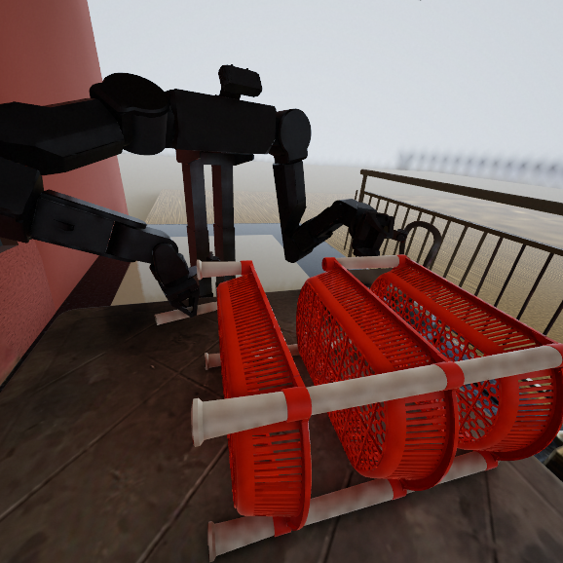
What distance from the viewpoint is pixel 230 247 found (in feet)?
3.103

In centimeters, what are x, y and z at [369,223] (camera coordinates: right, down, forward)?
(20.7, -13.6, 63.2)

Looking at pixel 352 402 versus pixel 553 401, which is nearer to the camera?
pixel 352 402

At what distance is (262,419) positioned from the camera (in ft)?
0.679

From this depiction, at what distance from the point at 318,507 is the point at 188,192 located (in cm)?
80.7

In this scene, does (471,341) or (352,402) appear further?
(471,341)

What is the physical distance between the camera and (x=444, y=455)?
28.2 centimetres

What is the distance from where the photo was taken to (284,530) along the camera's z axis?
30.3 cm

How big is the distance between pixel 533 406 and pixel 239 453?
344 mm

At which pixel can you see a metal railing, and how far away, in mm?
(546,205), 1169 mm

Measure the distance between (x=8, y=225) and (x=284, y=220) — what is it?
2.223ft

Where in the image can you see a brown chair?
(438, 242)

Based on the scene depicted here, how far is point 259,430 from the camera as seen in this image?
0.233m

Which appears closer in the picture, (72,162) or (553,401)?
(553,401)

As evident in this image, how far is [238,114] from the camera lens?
2.183ft

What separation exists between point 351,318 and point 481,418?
0.205 metres

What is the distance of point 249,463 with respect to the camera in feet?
0.762

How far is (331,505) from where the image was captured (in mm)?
322

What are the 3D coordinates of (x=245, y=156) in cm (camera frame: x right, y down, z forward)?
(-10.2, -36.0, 78.2)
